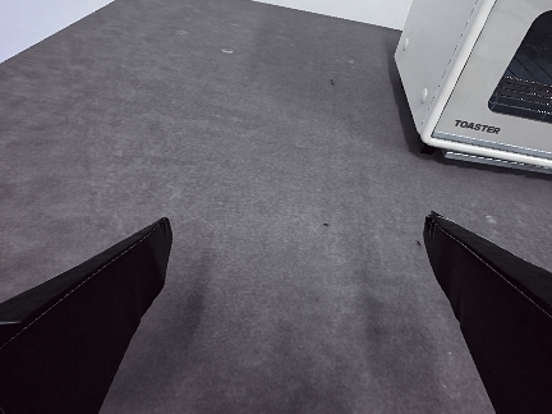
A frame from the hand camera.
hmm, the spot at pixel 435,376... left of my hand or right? Right.
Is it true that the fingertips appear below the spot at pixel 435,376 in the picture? Nope.
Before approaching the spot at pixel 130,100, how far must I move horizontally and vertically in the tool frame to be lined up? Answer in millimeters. 162 millimeters left and 13 millimeters down.
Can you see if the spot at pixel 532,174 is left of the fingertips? Nope.
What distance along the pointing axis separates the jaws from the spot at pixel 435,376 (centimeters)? Approx. 1.8 centimeters.
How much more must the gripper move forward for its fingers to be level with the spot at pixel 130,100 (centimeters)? Approx. 24.0 centimeters.
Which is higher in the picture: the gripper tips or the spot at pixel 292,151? The spot at pixel 292,151.
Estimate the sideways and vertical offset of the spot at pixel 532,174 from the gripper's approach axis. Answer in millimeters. 246 millimeters right and 92 millimeters down.
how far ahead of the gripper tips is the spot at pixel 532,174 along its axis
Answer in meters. Approx. 0.220 meters.
